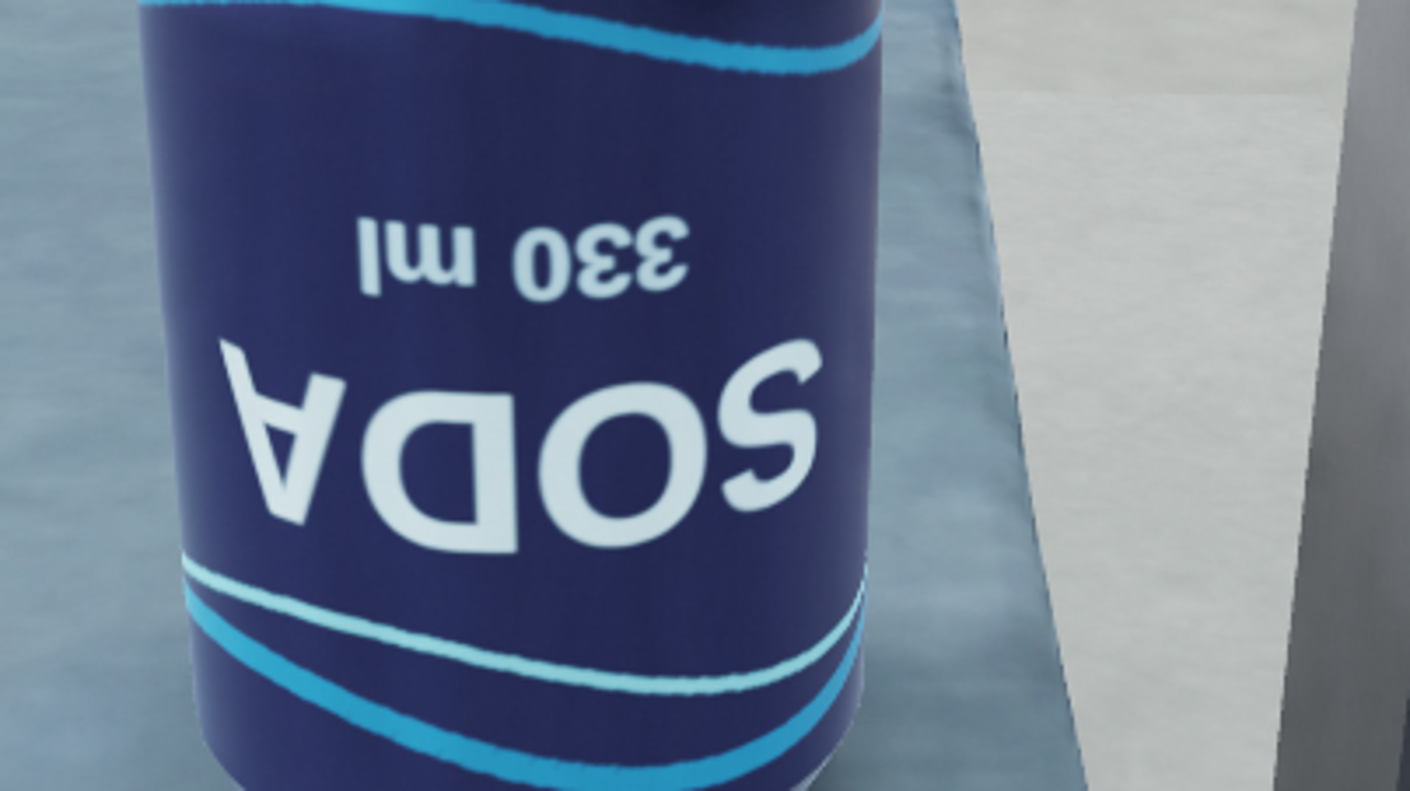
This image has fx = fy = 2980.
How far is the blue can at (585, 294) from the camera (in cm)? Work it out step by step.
Actual size ≈ 6.1 cm
Opposite edges: (158, 294), (873, 294)
Apparent size = 873 − 158 = 715 px
Distance from the camera = focal length × actual size / apparent size = 2980 × 6.1 / 715 = 25.4 cm
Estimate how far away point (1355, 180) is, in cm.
64.3
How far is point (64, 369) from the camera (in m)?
0.385
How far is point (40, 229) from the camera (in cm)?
42.5
